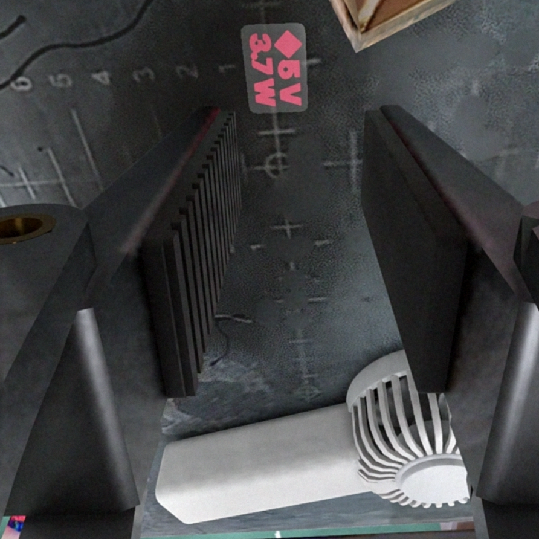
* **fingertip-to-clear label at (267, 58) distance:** 3.0 cm
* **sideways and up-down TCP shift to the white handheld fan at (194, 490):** 4.2 cm left, 13.7 cm down
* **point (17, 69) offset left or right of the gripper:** 6.6 cm left
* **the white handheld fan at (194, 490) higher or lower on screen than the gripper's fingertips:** lower
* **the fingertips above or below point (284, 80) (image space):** below
